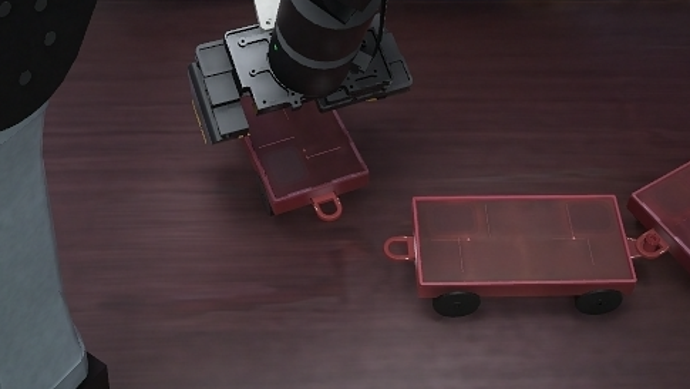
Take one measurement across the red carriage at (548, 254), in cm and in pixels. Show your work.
Physical size ≈ 17.8 cm
Opposite edges: (388, 258), (638, 253)
Size in the image = √((638 − 388)² + (258 − 253)²) = 250 px
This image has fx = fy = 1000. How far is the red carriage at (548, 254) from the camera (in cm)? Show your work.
Distance from the camera = focal length × physical size ÷ size in the image = 1000 × 17.8 ÷ 250 = 71.2 cm
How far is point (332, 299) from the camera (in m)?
0.708
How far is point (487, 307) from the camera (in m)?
0.711
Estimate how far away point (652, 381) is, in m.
0.679
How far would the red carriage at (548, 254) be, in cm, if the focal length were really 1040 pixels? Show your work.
Distance from the camera = focal length × physical size ÷ size in the image = 1040 × 17.8 ÷ 250 = 74.0 cm
